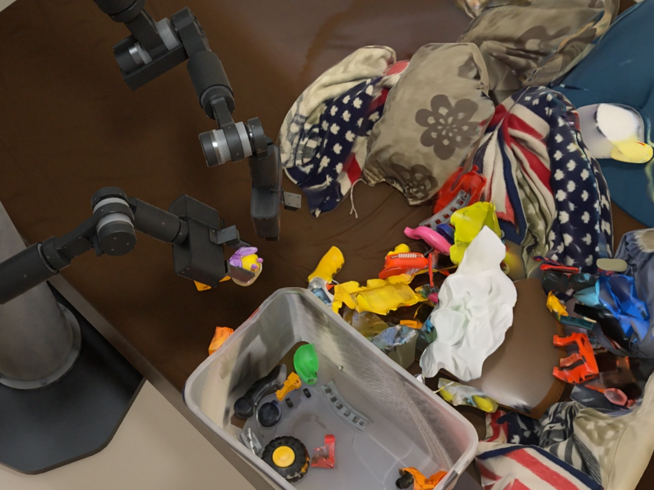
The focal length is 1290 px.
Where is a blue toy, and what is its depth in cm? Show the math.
Location: (622, 290)
Endpoints: (602, 258), (641, 342)
Size in pixels = sqrt((641 - 602)^2 + (342 - 258)^2) = 93 px
Actual size: about 16.2 cm
Depth = focal length * actual size / size in pixels = 1290 * 16.2 / 93 = 224.7 cm
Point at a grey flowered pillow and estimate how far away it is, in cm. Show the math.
Location: (429, 126)
Endpoints: (374, 185), (544, 2)
Size in pixels = sqrt((544 - 374)^2 + (185 - 2)^2) = 250 px
Actual size: about 51.5 cm
Depth = focal length * actual size / size in pixels = 1290 * 51.5 / 250 = 265.7 cm
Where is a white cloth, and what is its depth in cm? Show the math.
Location: (478, 331)
Endpoints: (451, 373), (499, 238)
Size in pixels = sqrt((499 - 451)^2 + (373 - 238)^2) = 143 px
Actual size: about 26.1 cm
Depth = focal length * actual size / size in pixels = 1290 * 26.1 / 143 = 235.4 cm
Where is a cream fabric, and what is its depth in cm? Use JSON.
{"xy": [615, 457], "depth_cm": 210.9}
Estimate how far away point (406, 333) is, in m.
2.280
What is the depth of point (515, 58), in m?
2.564
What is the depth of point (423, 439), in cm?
228.7
